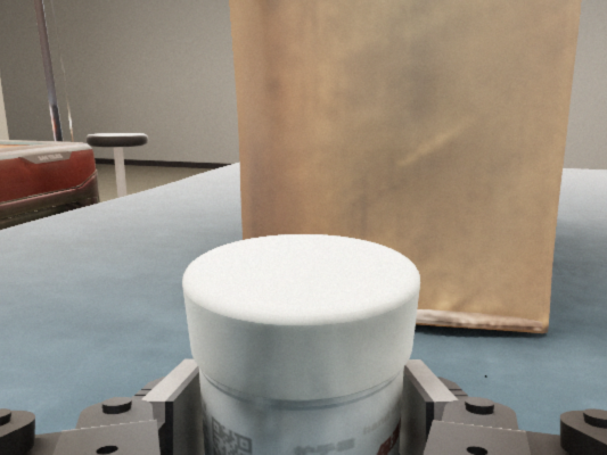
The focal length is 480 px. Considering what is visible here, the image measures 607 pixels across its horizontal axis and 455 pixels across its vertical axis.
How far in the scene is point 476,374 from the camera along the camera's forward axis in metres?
0.180

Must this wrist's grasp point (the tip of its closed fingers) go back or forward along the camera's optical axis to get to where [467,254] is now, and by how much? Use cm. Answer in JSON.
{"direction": "forward", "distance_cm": 7.6}

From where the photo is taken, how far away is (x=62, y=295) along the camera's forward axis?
0.835 feet

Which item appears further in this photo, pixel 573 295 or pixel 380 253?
pixel 573 295

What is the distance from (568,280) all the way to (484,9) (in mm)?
174

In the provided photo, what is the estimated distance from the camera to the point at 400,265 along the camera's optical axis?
0.110 meters

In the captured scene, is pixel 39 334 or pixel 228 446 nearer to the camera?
pixel 228 446

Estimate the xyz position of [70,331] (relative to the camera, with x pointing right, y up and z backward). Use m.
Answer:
(-0.102, -0.046, -0.214)

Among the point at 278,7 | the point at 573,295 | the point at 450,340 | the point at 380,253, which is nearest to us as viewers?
the point at 380,253

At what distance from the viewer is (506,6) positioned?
0.574 feet

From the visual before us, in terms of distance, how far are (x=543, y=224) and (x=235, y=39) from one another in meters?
0.145

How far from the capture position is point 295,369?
8.9 cm

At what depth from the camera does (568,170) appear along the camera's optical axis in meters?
0.768

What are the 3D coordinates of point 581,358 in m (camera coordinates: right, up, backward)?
(0.111, -0.052, -0.191)

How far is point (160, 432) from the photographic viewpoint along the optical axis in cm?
9.2

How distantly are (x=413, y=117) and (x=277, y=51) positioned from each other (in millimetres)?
60

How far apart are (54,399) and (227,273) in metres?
0.102

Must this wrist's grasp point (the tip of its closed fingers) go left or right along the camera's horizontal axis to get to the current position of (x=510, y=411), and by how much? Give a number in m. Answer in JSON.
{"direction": "right", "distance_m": 0.037}

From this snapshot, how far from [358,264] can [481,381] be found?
0.313 ft

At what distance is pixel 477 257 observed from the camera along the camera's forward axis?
0.202 m

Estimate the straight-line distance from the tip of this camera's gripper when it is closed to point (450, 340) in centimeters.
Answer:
10.2

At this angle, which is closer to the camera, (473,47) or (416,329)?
(473,47)

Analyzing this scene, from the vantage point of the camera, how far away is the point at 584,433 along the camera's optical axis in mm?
75

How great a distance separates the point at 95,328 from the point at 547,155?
0.204 m

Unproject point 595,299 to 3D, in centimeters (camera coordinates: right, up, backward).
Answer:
(15.2, -3.8, -25.0)

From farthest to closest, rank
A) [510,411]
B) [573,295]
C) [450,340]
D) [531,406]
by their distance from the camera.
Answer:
[573,295]
[450,340]
[531,406]
[510,411]

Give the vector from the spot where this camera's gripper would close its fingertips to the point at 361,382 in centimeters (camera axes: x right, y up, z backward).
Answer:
(1.2, 1.6, 3.3)
